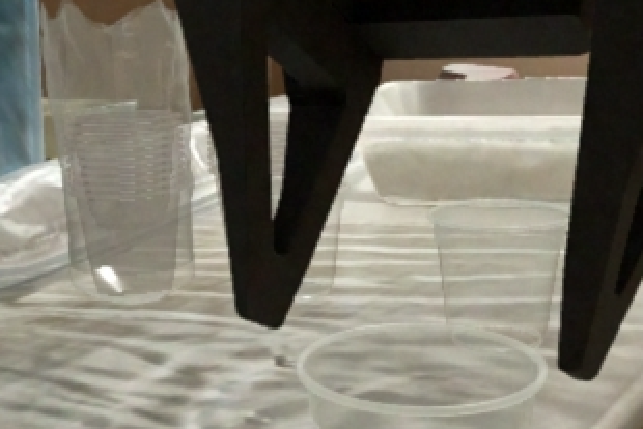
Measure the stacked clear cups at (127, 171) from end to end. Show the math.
Actual span ≈ 10.6 cm
Endpoints: (111, 25), (143, 302)
Apparent span = √((143 - 111)² + (302 - 25)²) = 279 px
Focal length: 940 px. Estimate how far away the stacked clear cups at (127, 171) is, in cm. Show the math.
Depth = focal length · actual span / apparent span = 940 · 10.6 / 279 = 35.7 cm
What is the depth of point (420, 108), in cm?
83.5
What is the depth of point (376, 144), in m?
0.546
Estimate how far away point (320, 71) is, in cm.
21.1
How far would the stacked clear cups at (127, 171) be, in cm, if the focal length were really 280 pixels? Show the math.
Depth = focal length · actual span / apparent span = 280 · 10.6 / 279 = 10.6 cm
